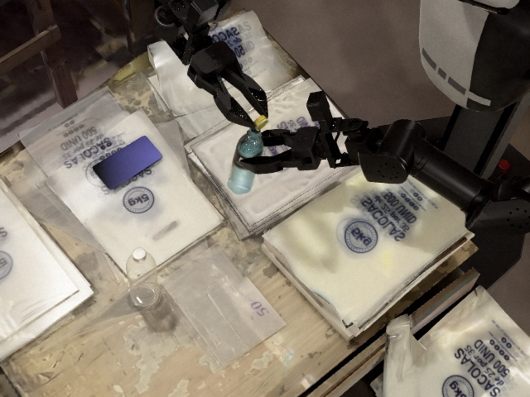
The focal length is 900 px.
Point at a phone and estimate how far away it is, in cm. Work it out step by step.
Position in the image: (109, 170)
Endpoints: (100, 180), (154, 144)
Apparent span = √((154 − 100)² + (180 − 144)²) = 65 px
Actual span ≈ 15.0 cm
Depth = focal length × actual span ÷ apparent span = 900 × 15.0 ÷ 65 = 207.7 cm
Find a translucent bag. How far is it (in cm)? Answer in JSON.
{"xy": [59, 218], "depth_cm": 204.0}
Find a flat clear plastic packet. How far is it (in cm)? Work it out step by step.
Position in the image: (219, 279)
Endpoints: (191, 260), (255, 346)
Apparent span = √((255 − 191)² + (346 − 260)²) = 107 px
Actual span ≈ 24.5 cm
Depth = focal length × actual span ÷ apparent span = 900 × 24.5 ÷ 107 = 206.1 cm
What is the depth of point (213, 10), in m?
1.611
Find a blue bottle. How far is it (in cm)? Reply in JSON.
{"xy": [235, 184], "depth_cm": 196.4}
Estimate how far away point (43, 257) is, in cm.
196.0
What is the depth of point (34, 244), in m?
1.972
